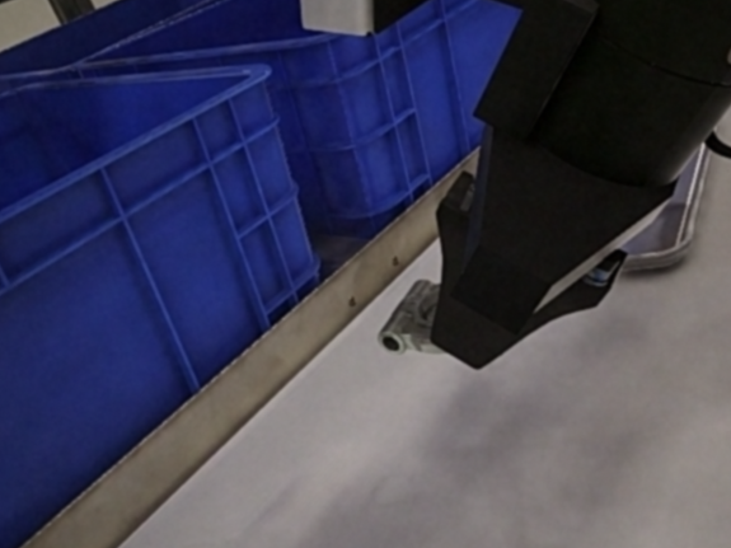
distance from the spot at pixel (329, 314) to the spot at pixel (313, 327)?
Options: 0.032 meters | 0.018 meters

0.018 meters

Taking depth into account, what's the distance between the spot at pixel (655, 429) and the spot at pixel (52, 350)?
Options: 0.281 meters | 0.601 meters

0.281 meters

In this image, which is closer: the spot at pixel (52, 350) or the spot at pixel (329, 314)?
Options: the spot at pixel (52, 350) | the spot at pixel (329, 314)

the spot at pixel (52, 350)

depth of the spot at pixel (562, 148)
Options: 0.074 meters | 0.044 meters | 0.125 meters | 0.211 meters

0.211 meters

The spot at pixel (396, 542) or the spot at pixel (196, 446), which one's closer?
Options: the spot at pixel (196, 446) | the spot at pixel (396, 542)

the spot at pixel (396, 542)

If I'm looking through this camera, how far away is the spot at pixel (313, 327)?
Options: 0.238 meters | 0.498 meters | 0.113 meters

0.498 meters

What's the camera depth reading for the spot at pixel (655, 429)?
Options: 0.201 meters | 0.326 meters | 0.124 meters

0.326 meters

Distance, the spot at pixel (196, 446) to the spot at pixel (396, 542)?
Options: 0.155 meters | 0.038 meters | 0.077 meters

0.155 meters

